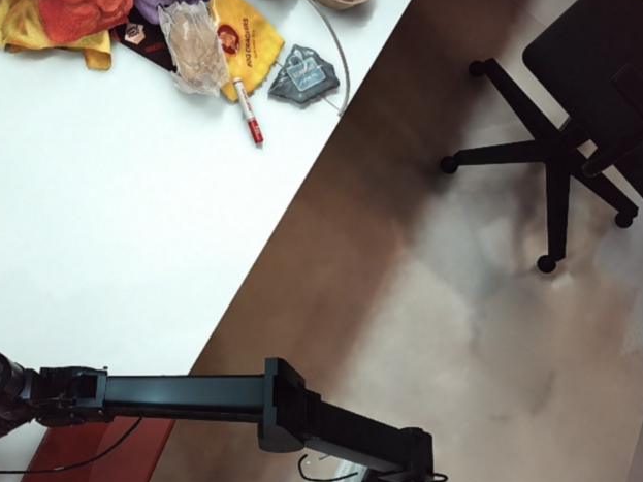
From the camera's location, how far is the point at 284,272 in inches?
102.33

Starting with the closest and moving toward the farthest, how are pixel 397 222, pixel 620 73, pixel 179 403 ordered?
1. pixel 179 403
2. pixel 620 73
3. pixel 397 222

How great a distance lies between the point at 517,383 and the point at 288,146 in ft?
4.16

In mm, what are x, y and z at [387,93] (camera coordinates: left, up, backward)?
(-181, 404, -2989)

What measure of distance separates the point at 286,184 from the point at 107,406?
1.959 feet

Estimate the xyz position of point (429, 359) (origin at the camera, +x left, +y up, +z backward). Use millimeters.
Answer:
(-268, -293, -2702)

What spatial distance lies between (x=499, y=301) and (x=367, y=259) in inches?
15.73

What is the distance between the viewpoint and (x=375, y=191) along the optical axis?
2.83 m

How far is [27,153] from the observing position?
1.56 m

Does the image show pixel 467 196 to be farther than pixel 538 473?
Yes

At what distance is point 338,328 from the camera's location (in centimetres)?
260.9

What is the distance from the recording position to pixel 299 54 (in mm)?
1855

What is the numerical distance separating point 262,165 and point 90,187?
29.4 cm

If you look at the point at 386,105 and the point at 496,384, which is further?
the point at 386,105

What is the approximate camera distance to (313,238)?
2678mm

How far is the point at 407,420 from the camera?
8.529 feet

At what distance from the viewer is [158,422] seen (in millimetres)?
1473
